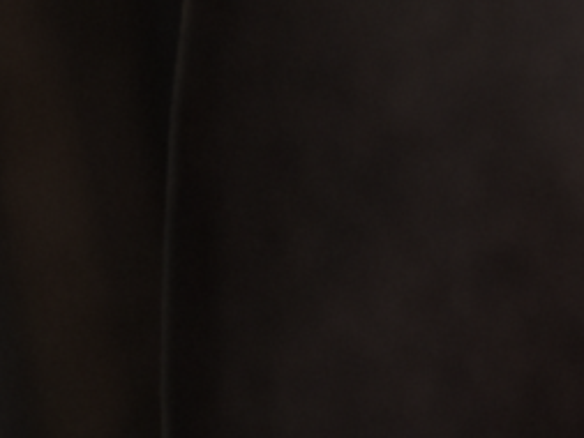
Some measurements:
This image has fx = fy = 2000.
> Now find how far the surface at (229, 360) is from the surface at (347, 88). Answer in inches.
approximately 1.0 in
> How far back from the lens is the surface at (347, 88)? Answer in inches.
approximately 6.2 in
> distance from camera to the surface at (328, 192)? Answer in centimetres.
approximately 15.9 cm
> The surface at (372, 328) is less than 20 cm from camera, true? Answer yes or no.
yes
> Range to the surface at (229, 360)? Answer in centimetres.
approximately 16.4 cm
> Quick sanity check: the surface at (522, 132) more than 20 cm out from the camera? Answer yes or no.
no
